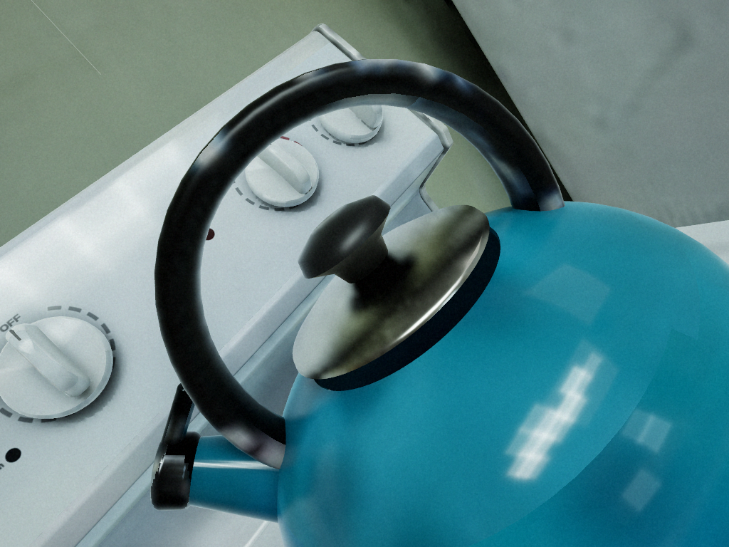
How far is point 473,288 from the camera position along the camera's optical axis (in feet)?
0.87

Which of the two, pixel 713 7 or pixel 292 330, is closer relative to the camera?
pixel 292 330

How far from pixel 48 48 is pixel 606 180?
587mm

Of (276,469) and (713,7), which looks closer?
(276,469)

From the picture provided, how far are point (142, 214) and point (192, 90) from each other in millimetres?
226

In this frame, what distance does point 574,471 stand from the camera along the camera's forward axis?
0.292 feet

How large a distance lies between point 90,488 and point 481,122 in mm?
236

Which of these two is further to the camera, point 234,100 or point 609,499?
point 234,100

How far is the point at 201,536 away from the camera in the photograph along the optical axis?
273 millimetres

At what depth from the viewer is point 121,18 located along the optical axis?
384 mm

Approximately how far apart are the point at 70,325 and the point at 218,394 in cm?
11.5

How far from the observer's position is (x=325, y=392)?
142mm

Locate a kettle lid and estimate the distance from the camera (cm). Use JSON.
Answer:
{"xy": [418, 266], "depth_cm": 13.3}

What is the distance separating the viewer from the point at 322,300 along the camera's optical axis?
168 millimetres

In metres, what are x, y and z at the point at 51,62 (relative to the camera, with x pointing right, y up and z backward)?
(-0.268, 0.181, -0.355)

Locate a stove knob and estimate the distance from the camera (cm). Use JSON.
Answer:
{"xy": [53, 375], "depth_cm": 18.6}

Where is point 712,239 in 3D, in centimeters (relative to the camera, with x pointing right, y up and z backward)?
(19.3, 1.9, -23.0)

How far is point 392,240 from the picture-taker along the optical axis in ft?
0.54

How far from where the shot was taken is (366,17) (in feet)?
1.71
